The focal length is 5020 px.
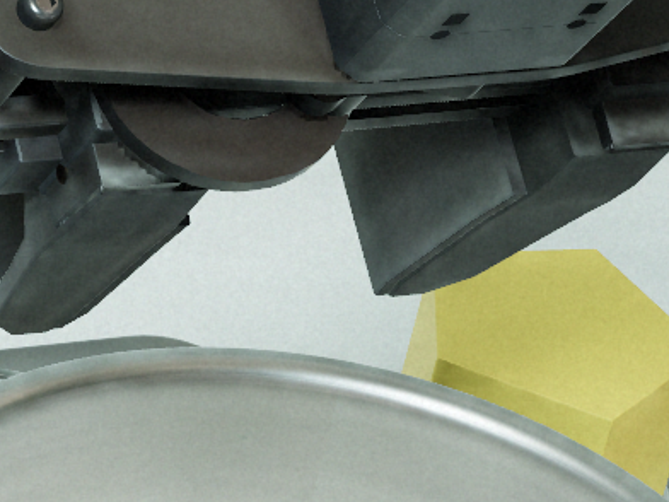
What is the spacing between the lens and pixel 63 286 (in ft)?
1.781

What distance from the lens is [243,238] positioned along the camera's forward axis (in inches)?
29.58

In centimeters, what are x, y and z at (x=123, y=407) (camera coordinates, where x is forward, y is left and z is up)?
(62.6, 2.6, -1.9)

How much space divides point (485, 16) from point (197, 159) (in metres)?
0.034

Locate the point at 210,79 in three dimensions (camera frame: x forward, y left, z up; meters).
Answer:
(0.506, 0.012, 0.017)

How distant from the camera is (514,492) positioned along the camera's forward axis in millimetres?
633

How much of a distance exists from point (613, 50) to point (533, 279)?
16.3cm

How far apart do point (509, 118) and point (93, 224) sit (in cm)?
5.5

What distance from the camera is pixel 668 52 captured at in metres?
0.544

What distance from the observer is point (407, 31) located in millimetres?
501

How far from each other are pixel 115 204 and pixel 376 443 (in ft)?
0.408

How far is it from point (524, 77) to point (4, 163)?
5.5 centimetres

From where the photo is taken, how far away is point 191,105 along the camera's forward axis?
20.25 inches

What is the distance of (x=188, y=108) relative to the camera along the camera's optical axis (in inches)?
20.24

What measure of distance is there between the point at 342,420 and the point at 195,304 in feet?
0.342

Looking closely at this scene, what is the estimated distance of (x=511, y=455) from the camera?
0.630 m

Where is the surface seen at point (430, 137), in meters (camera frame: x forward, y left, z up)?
(0.563, -0.011, 0.013)

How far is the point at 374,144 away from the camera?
0.575 meters
